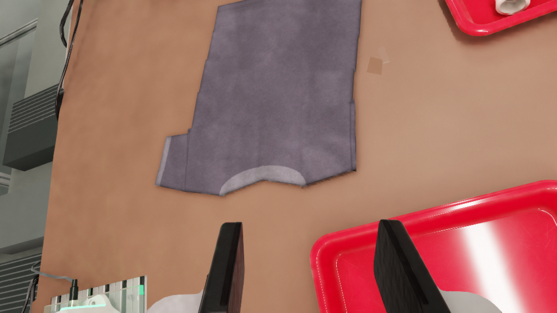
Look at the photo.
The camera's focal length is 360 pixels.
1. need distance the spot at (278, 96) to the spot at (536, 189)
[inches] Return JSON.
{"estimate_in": 16.0}
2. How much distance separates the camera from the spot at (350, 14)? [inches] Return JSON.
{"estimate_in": 25.6}
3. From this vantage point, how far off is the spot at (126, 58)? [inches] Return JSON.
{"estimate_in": 33.9}
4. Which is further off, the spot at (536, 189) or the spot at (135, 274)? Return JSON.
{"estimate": "spot at (135, 274)"}
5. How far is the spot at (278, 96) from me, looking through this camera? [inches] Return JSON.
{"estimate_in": 25.7}
